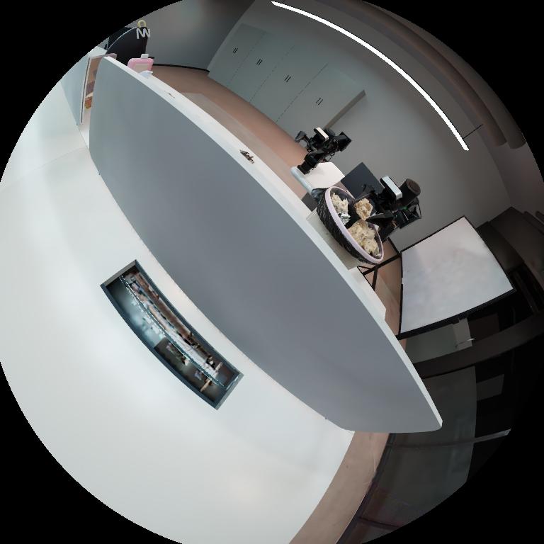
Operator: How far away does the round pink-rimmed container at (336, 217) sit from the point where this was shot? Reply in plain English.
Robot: It's about 427 mm away.
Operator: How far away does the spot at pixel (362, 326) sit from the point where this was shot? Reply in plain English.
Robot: It's about 200 mm away.
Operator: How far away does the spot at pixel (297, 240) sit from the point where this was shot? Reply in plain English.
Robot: It's about 183 mm away.
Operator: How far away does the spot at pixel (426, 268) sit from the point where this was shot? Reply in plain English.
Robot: It's about 1356 mm away.
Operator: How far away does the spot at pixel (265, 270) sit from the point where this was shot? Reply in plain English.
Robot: It's about 228 mm away.
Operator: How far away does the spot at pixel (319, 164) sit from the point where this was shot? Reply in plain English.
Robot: It's about 1299 mm away.
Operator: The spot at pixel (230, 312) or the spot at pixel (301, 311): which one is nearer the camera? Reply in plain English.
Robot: The spot at pixel (301, 311) is the nearer one.
